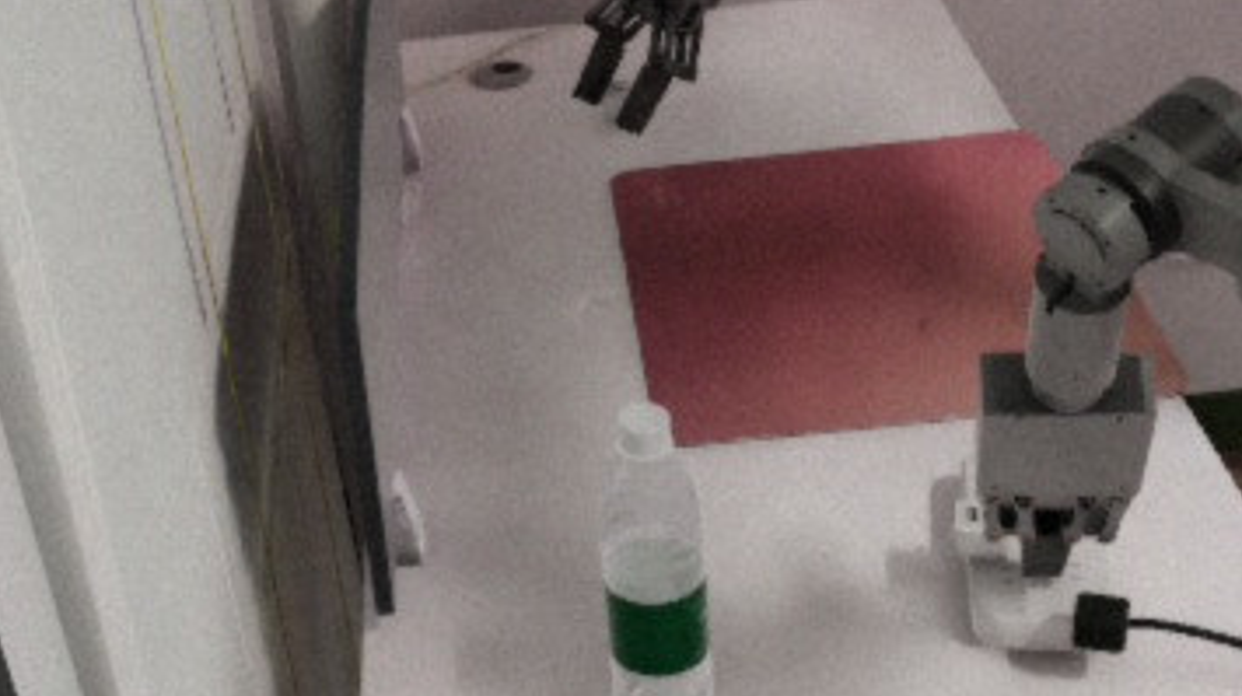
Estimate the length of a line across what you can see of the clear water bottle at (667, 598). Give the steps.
Real size ≈ 5.8 cm
Edges: (605, 603), (706, 595)
Size in the image = √((706 - 605)² + (603 - 595)²) = 101 px
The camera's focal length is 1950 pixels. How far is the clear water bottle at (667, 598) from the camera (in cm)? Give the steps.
Depth = focal length × real size / size in the image = 1950 × 5.8 / 101 = 112.0 cm
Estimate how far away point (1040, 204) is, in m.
0.94
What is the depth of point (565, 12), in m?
2.25
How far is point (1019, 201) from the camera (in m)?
1.70
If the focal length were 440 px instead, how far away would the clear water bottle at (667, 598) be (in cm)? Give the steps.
Depth = focal length × real size / size in the image = 440 × 5.8 / 101 = 25.3 cm
